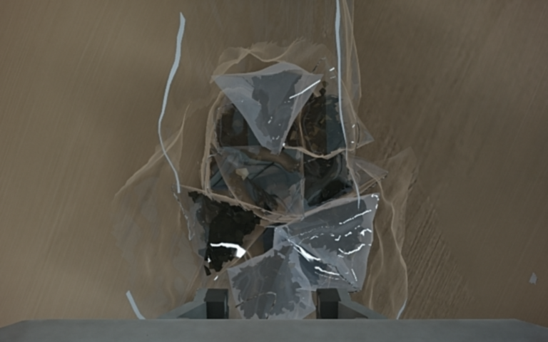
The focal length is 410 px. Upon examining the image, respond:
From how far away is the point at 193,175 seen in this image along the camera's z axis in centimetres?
24.7

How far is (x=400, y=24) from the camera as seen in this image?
241 millimetres

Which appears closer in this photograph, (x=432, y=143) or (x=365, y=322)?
(x=365, y=322)

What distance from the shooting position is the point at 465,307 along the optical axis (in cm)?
25.0

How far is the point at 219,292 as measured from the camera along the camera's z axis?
0.194 metres

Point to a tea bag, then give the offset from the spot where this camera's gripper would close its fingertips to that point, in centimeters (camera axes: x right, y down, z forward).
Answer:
[274, 297], offset (0.1, -0.5, -1.1)

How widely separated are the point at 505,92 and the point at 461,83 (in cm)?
2.6

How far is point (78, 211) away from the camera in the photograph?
0.816 ft

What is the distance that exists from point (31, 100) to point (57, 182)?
0.165 ft

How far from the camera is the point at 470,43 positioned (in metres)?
0.241

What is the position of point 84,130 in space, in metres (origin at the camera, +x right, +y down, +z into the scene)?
(-0.112, -0.024, 0.246)

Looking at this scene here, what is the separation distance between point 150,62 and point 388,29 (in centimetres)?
14.0

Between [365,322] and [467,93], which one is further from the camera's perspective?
[467,93]

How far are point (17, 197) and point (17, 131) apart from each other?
0.129 feet

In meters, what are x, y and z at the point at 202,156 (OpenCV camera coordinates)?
(-0.043, -0.009, 0.246)

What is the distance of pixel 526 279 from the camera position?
24.9 cm

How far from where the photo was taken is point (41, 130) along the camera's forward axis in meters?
0.246
